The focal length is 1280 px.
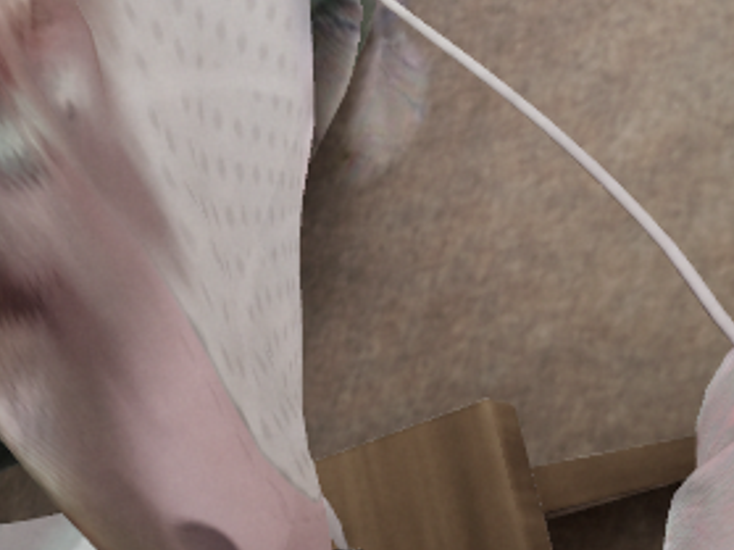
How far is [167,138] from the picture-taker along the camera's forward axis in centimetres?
8.5

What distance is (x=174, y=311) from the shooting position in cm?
6.9

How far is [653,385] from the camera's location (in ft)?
2.122

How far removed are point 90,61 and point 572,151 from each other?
0.124 meters

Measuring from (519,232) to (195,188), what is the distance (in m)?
0.626

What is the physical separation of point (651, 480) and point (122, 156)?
0.510 metres

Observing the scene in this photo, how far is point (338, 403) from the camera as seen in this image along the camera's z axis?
76.1 centimetres

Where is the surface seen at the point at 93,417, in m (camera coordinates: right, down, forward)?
(-0.014, 0.007, 0.063)

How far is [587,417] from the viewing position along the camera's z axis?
26.19 inches

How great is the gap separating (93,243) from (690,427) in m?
0.596

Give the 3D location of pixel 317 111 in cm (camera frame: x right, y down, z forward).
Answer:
(-2.7, -8.7, 67.8)

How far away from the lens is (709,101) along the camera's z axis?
652 mm

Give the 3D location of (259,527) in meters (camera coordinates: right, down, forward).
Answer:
(-0.006, 0.014, 0.070)

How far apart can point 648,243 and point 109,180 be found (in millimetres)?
609

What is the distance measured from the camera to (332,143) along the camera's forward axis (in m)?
0.796

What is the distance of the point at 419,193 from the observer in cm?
75.0

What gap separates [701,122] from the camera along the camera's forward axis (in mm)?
653
